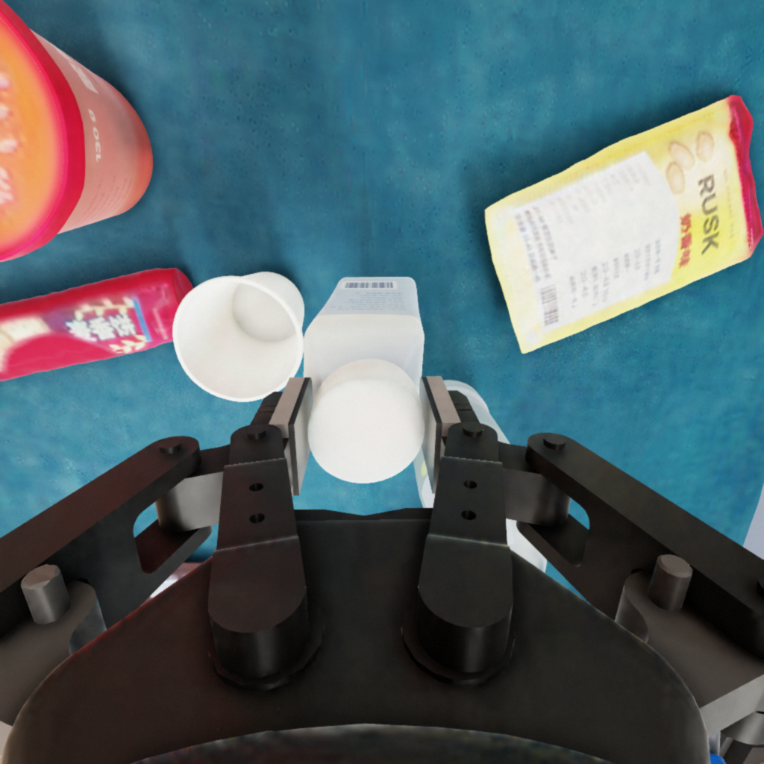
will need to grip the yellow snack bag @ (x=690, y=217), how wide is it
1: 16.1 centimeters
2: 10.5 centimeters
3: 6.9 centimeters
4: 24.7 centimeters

2

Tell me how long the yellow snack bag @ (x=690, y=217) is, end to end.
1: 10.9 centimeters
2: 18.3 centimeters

2

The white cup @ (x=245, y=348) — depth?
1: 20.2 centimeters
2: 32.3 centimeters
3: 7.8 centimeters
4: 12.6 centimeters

2

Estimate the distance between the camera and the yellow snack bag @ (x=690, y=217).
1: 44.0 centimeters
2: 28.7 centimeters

2

